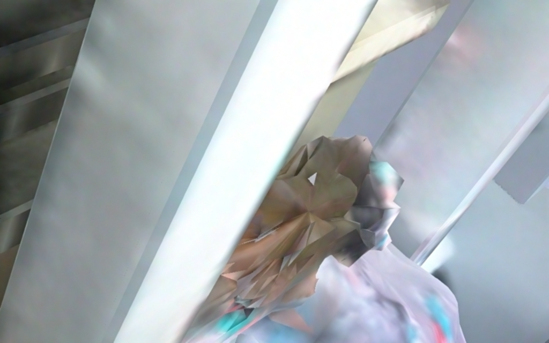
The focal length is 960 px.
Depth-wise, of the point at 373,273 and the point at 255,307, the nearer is the point at 255,307.
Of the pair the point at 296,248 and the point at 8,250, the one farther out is the point at 296,248.
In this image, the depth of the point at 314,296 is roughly 0.346 m.
